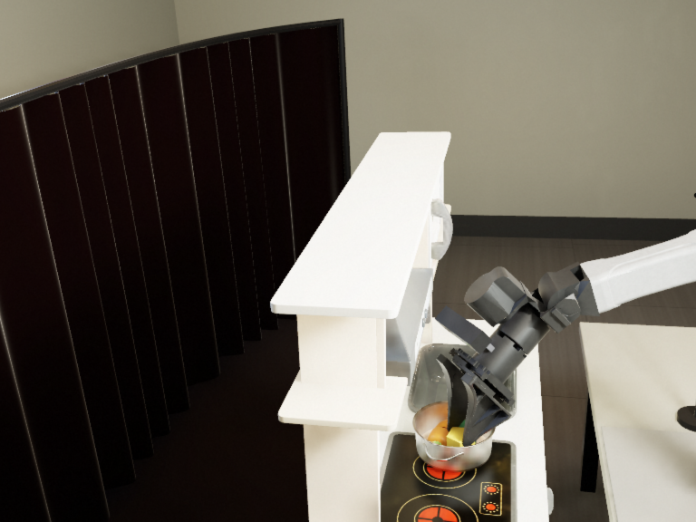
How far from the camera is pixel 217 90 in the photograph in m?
2.37

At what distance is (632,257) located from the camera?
1068 millimetres

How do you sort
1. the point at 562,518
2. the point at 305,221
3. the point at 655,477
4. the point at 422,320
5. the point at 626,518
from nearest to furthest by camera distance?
the point at 422,320, the point at 626,518, the point at 655,477, the point at 562,518, the point at 305,221

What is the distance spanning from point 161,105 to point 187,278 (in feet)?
1.71

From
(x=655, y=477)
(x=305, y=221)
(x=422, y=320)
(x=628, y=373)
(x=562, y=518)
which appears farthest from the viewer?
(x=305, y=221)

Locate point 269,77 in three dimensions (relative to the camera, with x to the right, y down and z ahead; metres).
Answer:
(-0.255, -0.596, 2.511)

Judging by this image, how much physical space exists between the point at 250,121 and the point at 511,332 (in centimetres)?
159.1

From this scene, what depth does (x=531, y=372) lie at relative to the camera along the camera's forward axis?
1.39 metres

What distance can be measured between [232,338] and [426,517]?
161.5 centimetres

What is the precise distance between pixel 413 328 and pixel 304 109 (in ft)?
5.99

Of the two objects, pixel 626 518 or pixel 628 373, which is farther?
pixel 628 373

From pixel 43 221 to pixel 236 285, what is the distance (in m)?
0.99

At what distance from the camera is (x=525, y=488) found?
43.44 inches

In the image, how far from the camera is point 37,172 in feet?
5.37

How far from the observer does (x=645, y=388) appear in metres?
1.55

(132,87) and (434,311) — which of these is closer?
(132,87)

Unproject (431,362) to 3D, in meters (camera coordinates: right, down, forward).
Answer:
(0.159, 0.194, 1.485)

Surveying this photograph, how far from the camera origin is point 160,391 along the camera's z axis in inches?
84.46

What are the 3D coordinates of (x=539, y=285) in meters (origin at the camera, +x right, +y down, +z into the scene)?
(0.274, 0.034, 1.122)

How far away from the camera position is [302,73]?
2.61m

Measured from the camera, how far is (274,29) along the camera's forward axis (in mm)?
2480

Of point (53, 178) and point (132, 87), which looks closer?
point (53, 178)

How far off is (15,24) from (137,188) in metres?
0.74
